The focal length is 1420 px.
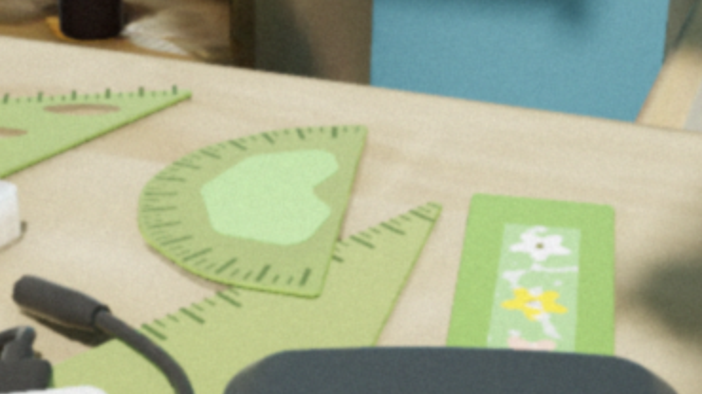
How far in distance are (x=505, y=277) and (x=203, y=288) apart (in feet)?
0.213

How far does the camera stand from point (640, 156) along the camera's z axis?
37.1 cm

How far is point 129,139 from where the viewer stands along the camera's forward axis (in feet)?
1.246

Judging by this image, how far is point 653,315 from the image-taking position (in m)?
0.297

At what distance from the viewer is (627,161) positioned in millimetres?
367

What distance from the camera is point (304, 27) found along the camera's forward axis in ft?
5.113

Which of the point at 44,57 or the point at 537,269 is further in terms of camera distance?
the point at 44,57

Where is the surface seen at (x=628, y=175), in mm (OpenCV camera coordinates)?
(70, -6, 360)

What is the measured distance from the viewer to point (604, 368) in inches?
9.71

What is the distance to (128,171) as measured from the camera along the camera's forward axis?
36.1 centimetres

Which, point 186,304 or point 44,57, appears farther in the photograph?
point 44,57

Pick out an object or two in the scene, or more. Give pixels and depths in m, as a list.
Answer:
- green protractor (258,233): 0.320 m

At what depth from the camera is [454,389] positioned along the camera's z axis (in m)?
0.241

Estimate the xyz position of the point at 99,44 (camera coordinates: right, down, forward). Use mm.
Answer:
(-278, -169, 1562)

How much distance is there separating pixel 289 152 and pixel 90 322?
0.101 meters

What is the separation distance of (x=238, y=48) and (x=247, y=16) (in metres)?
0.037

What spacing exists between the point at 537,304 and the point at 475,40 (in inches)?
58.13

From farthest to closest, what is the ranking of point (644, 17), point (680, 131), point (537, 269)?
point (644, 17)
point (680, 131)
point (537, 269)
